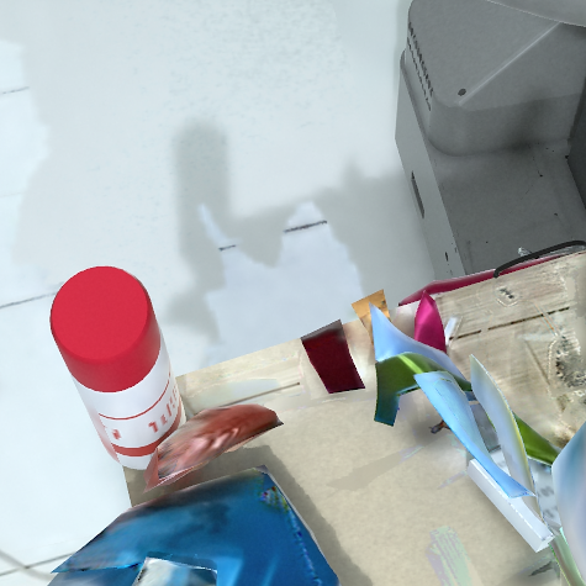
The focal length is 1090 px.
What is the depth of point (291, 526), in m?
0.71
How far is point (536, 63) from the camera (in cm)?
142.5
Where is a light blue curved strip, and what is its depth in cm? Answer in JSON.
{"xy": [454, 405], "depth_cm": 69.0}
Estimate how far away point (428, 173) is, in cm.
156.4
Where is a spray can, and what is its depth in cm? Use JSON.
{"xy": [89, 339], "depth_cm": 65.4}
